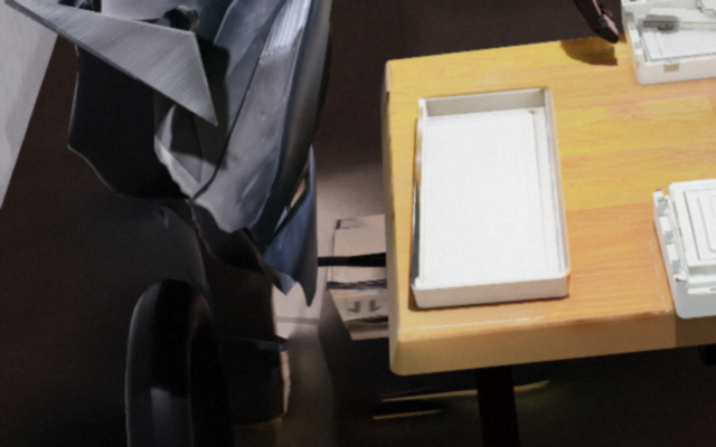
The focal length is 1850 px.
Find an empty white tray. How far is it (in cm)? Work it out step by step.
Pixel: (510, 146)
Opposite edges: (414, 202), (562, 190)
Span in the image = √((562 − 414)² + (202 − 190)²) = 148 px
Actual span ≈ 19.0 cm
Distance from the camera = focal length × actual span ÷ span in the image = 1850 × 19.0 ÷ 148 = 237.5 cm
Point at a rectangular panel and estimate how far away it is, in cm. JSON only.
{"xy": [697, 300], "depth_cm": 213.4}
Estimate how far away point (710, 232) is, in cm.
220.0
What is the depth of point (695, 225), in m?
2.219
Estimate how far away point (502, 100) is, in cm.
261.5
